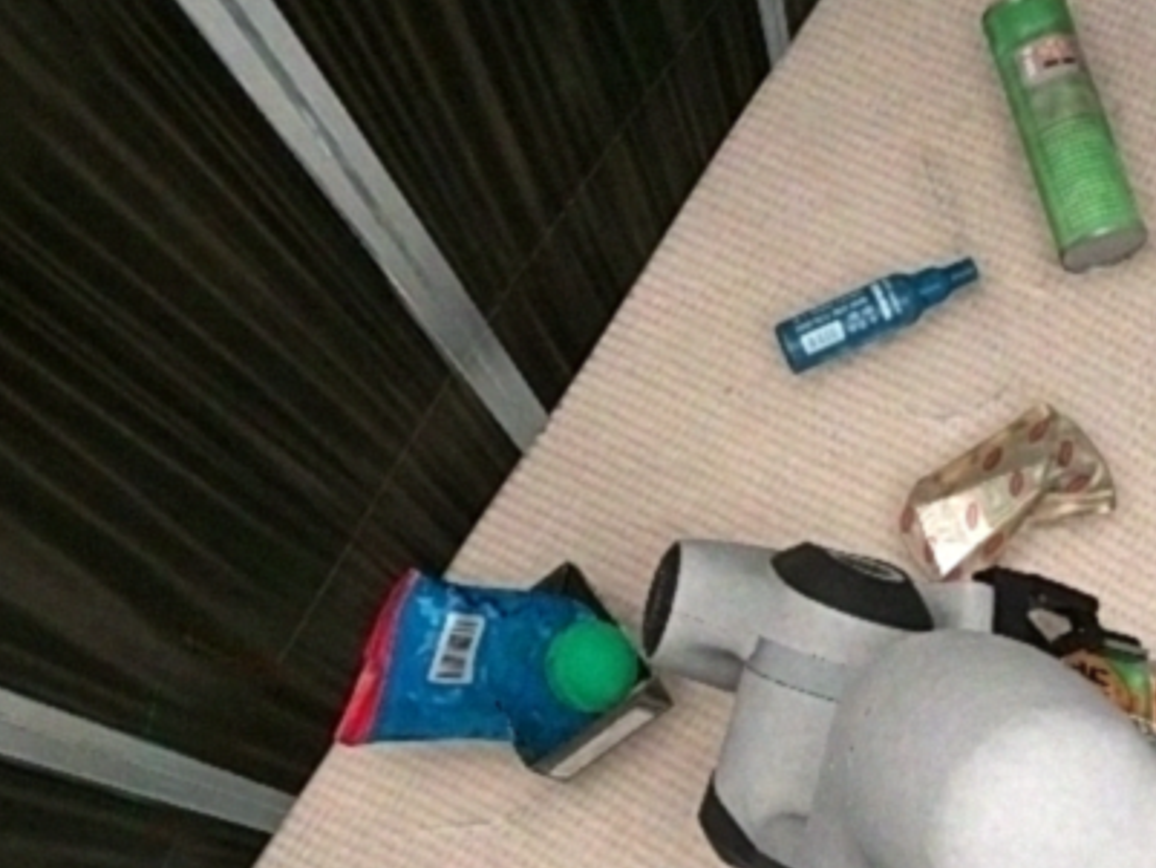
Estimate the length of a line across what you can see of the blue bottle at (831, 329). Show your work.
Real size ≈ 10.7 cm
Edges: (783, 351), (919, 291)
Apparent size = √((919 − 783)² + (351 − 291)²) = 149 px
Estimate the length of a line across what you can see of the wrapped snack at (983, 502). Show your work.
Real size ≈ 15.3 cm
Edges: (905, 542), (1095, 446)
Apparent size = √((1095 − 905)² + (542 − 446)²) = 213 px
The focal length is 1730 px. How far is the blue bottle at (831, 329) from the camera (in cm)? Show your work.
Distance = focal length × real size ÷ apparent size = 1730 × 10.7 ÷ 149 = 124.2 cm
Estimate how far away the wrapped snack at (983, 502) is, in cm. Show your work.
Distance = focal length × real size ÷ apparent size = 1730 × 15.3 ÷ 213 = 124.3 cm
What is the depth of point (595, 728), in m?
1.17
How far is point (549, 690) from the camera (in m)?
1.19
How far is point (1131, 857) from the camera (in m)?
0.58
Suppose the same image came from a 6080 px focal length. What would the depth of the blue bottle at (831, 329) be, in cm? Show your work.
Distance = focal length × real size ÷ apparent size = 6080 × 10.7 ÷ 149 = 436.6 cm
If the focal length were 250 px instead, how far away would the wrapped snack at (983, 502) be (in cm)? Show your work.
Distance = focal length × real size ÷ apparent size = 250 × 15.3 ÷ 213 = 18.0 cm
